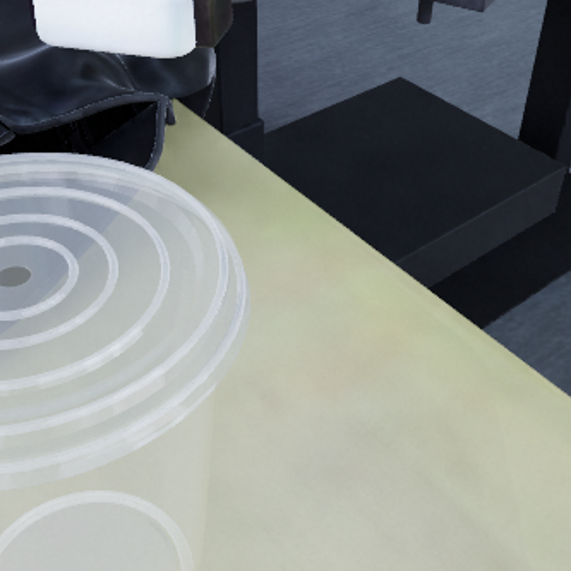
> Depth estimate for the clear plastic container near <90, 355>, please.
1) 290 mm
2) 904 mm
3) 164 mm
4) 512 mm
3) 164 mm
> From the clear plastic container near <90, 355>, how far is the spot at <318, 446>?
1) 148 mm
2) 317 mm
1) 148 mm
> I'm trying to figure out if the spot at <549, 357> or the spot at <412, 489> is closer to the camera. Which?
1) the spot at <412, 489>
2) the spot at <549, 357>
1) the spot at <412, 489>
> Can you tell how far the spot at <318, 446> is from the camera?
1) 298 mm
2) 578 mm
1) 298 mm
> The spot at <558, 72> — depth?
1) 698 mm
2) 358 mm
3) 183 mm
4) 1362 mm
4) 1362 mm
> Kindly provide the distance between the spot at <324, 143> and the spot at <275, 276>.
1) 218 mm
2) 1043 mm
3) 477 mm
2) 1043 mm
